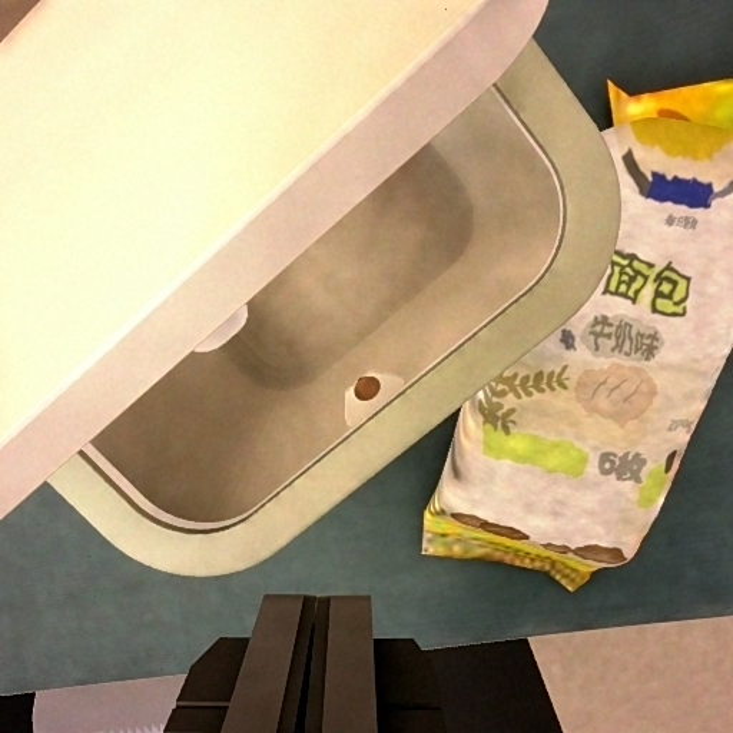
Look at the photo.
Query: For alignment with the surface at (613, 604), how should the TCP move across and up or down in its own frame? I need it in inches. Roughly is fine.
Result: 5 to the right and 5 down
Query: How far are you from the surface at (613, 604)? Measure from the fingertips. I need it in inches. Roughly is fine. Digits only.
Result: 12
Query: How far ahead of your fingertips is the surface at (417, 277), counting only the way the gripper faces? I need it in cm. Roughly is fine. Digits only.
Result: 21
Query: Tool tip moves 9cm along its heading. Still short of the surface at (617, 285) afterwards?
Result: yes
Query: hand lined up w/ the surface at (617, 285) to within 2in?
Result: no
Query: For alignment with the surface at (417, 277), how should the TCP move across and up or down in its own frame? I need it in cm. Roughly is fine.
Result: 3 to the right and 4 up
